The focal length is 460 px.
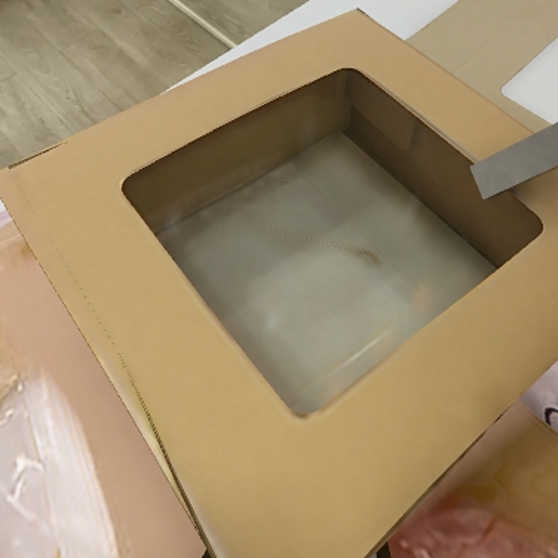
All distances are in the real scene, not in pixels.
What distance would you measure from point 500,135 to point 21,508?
0.763 feet

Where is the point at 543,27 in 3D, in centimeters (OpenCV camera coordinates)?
(20.2, -19.1, 31.6)

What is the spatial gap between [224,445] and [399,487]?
42mm

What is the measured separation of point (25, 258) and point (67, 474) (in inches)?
4.38

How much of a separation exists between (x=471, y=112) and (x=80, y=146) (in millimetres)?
138

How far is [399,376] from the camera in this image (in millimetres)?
116

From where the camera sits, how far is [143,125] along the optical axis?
0.17 m

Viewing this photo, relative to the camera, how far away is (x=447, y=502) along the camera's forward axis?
6.46 inches

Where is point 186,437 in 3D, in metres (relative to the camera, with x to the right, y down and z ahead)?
(-0.020, 0.037, 0.114)

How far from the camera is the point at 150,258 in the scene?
14.1 cm

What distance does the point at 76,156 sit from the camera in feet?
0.54

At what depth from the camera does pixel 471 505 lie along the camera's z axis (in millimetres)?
164

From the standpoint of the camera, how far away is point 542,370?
0.11 metres

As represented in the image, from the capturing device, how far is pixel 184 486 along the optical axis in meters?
0.11
